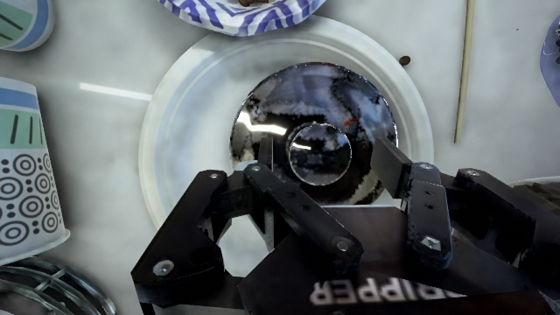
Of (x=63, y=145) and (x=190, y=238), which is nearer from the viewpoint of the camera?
(x=190, y=238)

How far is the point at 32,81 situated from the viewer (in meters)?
0.197

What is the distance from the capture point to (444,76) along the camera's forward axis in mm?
210

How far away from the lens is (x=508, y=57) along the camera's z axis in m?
0.209

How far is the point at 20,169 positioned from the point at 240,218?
0.150 metres

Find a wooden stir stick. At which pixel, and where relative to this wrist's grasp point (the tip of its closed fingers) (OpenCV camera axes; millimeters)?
(466, 60), offset (123, -71, 36)

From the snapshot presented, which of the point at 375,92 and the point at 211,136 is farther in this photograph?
the point at 211,136

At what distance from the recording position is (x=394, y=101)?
0.638 ft

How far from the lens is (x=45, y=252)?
0.723ft

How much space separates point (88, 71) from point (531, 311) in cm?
26.0

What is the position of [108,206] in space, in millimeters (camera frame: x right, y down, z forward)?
(-145, 41, 216)

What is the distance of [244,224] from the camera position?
0.222 meters

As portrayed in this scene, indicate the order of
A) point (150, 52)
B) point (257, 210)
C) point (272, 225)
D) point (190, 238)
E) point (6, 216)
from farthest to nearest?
1. point (150, 52)
2. point (6, 216)
3. point (257, 210)
4. point (272, 225)
5. point (190, 238)

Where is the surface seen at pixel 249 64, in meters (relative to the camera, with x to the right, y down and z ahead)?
(-0.023, -0.072, 0.197)

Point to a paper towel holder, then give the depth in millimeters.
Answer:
(22, 301), 192 millimeters

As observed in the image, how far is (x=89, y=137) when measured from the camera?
0.206 metres

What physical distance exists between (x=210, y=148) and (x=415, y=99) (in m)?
0.162

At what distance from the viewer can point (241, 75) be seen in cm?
20.0

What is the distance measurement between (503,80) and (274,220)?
236 millimetres
